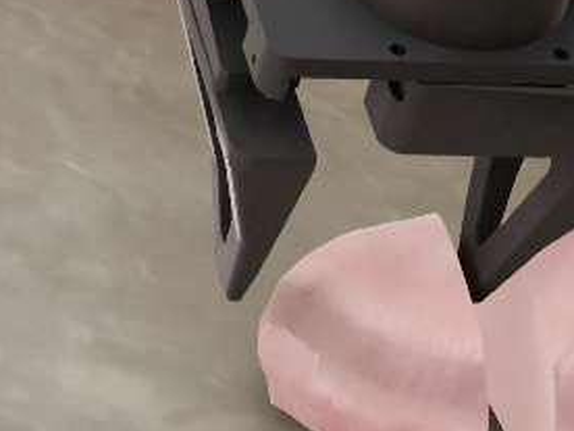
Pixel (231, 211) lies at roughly 1120 mm from the camera.
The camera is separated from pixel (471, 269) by 1145 mm.
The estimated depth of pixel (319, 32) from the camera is 1048 mm.
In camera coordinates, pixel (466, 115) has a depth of 1063 mm.
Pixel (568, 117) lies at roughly 1074 mm from the camera.
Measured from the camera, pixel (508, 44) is 1057 mm away.
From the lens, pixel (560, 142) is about 1076 mm away.
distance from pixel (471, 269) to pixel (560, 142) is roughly 77 mm
